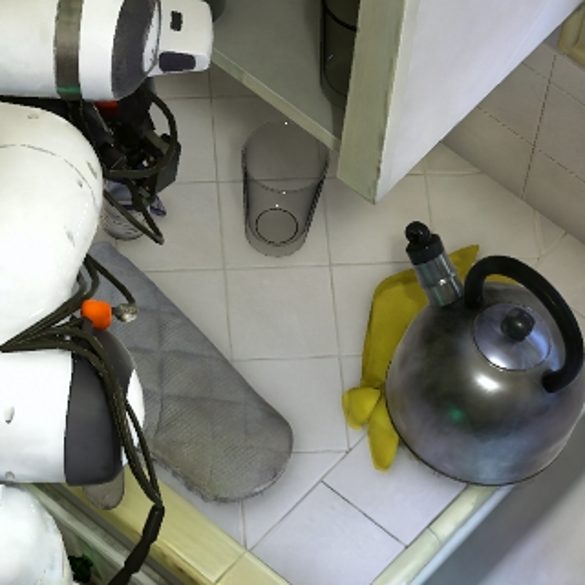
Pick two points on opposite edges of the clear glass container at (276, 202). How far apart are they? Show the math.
Physical span ≈ 7.9 cm
Edges: (243, 189), (321, 189)
Span in pixels = 321 - 243 = 78 px
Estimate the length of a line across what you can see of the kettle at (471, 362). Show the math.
Physical span ≈ 18.4 cm
Edges: (406, 331), (579, 415)
Span in pixels = √((579 - 406)² + (415 - 331)²) = 192 px
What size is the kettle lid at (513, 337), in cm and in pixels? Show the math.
Physical span ≈ 7.3 cm
Edges: (477, 319), (546, 353)
Span in pixels = √((546 - 477)² + (353 - 319)²) = 77 px
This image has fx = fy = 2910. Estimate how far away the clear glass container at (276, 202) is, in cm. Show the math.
Depth = focal length × physical span / span in pixels = 2910 × 7.9 / 78 = 294.7 cm
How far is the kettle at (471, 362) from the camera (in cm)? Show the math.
Depth = focal length × physical span / span in pixels = 2910 × 18.4 / 192 = 278.9 cm
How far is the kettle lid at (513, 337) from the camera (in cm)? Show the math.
Depth = focal length × physical span / span in pixels = 2910 × 7.3 / 77 = 275.9 cm
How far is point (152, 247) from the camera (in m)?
2.991
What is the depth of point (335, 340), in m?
2.935
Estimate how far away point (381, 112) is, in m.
2.497
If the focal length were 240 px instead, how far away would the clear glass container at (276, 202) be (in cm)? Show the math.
Depth = focal length × physical span / span in pixels = 240 × 7.9 / 78 = 24.3 cm
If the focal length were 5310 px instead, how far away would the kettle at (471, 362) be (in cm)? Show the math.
Depth = focal length × physical span / span in pixels = 5310 × 18.4 / 192 = 508.9 cm
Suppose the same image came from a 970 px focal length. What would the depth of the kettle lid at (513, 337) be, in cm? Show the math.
Depth = focal length × physical span / span in pixels = 970 × 7.3 / 77 = 92.0 cm
